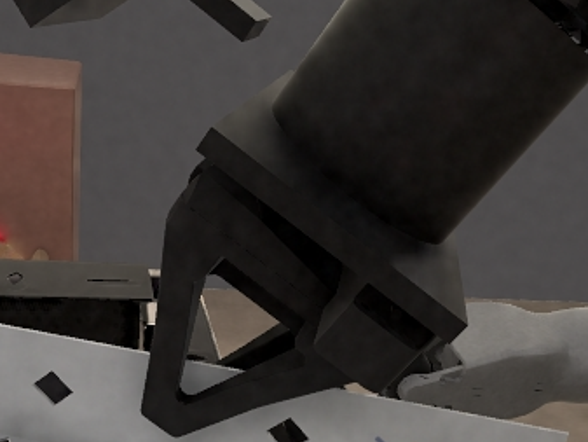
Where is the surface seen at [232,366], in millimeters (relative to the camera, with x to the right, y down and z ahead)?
(-19, 44, 223)

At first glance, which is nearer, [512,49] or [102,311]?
[512,49]

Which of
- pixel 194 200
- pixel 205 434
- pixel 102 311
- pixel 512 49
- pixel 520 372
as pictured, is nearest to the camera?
pixel 512 49

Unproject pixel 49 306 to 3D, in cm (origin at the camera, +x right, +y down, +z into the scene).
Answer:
(-14.6, 5.1, 44.2)

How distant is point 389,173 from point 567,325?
64.8cm

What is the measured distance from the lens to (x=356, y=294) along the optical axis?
161 mm

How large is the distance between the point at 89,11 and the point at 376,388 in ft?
0.398

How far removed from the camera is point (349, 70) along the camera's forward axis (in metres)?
0.169

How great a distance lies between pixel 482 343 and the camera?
701mm

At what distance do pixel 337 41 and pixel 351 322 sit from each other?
0.064m

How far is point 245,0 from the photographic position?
19.3 centimetres

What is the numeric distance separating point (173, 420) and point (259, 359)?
32 millimetres

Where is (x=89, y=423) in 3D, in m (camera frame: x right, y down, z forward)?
(-0.066, 0.065, 0.235)

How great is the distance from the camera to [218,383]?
0.721ft

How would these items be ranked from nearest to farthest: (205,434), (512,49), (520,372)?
1. (512,49)
2. (205,434)
3. (520,372)

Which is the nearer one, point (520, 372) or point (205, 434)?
point (205, 434)

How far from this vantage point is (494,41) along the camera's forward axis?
15.7 cm

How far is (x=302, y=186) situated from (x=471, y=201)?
0.159ft

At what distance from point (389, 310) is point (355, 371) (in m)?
0.016

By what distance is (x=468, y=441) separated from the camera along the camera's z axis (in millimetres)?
213

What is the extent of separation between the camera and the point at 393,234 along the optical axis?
0.169 m

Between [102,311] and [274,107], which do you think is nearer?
[274,107]

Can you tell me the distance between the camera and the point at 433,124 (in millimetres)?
163
